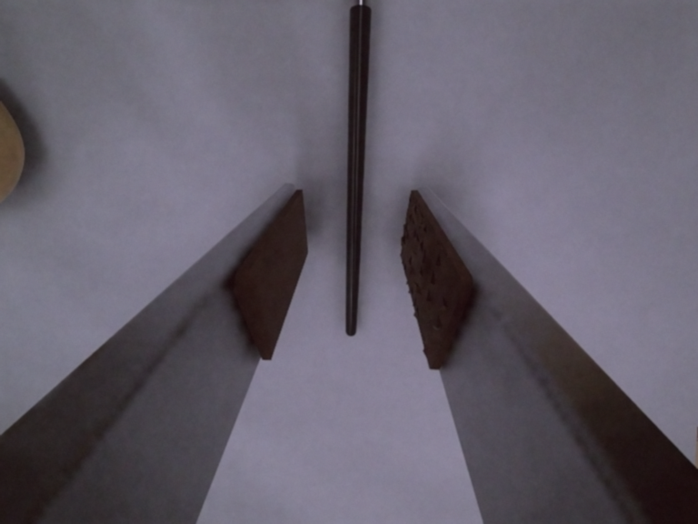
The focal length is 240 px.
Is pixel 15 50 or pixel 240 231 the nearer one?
pixel 240 231

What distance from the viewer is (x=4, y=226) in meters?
0.10

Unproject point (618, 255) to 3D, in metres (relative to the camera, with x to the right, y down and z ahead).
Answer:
(0.107, -0.003, 0.096)

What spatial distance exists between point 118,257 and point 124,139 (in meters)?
0.05

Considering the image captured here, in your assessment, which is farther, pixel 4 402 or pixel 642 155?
pixel 4 402

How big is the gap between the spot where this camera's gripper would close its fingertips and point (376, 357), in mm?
77

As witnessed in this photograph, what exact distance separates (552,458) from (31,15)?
149 millimetres

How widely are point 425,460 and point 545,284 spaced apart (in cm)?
15.4

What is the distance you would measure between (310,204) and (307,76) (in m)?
0.04

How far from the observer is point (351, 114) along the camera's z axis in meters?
0.07

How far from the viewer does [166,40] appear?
0.231 ft

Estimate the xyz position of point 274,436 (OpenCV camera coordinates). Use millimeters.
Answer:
(-51, 120, 166)

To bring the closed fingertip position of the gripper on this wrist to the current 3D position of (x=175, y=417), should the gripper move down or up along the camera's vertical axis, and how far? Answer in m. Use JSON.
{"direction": "down", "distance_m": 0.032}

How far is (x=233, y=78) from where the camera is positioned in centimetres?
7.4

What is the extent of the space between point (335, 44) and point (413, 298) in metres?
0.08

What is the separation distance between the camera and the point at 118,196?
0.304ft

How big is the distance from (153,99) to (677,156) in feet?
0.56

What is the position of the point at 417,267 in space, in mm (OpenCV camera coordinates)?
(18, 1, 65)

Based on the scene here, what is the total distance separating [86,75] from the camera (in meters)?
0.07

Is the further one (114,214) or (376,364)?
(376,364)

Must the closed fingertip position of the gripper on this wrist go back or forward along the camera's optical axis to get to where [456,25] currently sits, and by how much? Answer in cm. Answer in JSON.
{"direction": "back", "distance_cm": 1.9}

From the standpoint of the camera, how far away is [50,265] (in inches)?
4.25

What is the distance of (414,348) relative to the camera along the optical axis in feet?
0.41

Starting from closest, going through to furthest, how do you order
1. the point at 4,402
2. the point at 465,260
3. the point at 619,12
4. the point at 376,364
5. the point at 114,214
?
the point at 465,260 < the point at 619,12 < the point at 114,214 < the point at 376,364 < the point at 4,402

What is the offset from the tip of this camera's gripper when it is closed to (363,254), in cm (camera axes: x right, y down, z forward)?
(0.4, 1.0, 1.4)

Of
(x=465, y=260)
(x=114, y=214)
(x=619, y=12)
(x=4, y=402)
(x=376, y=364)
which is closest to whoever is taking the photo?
(x=465, y=260)

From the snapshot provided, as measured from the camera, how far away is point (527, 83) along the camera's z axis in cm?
7.2
